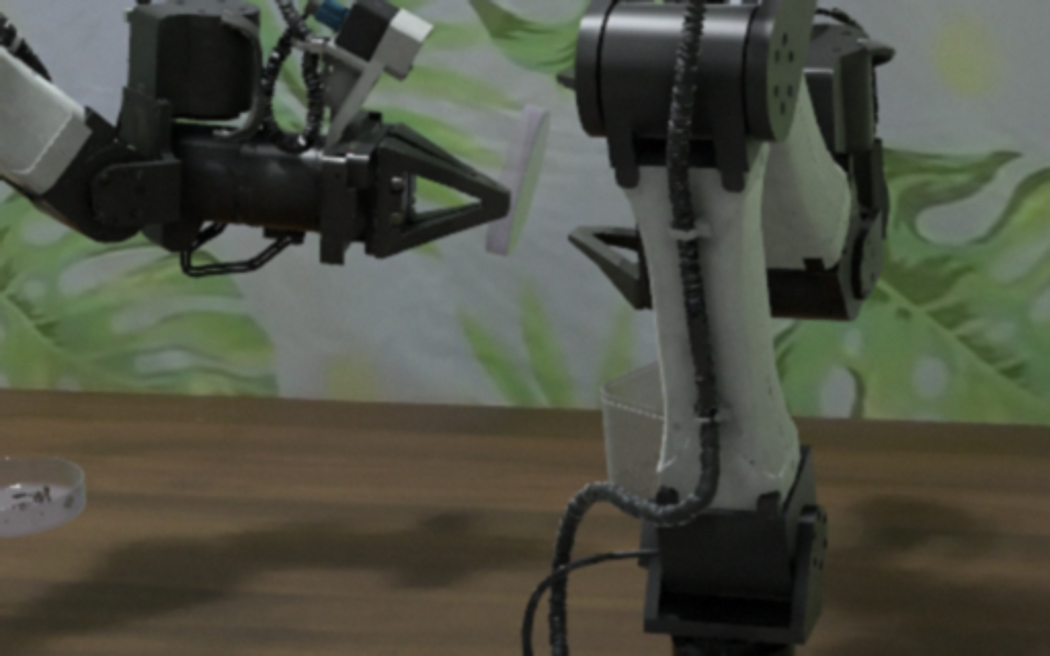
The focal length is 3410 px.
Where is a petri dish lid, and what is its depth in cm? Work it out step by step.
Position in the image: (523, 165)
Endpoints: (496, 256), (539, 106)
Size in the image = √((539 - 496)² + (256 - 106)²) = 156 px
Actual size ≈ 9.0 cm
Depth = focal length · actual size / size in the image = 3410 · 9.0 / 156 = 196.7 cm
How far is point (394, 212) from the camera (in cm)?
195.0
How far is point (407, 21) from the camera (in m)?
1.93
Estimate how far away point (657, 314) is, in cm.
161.6
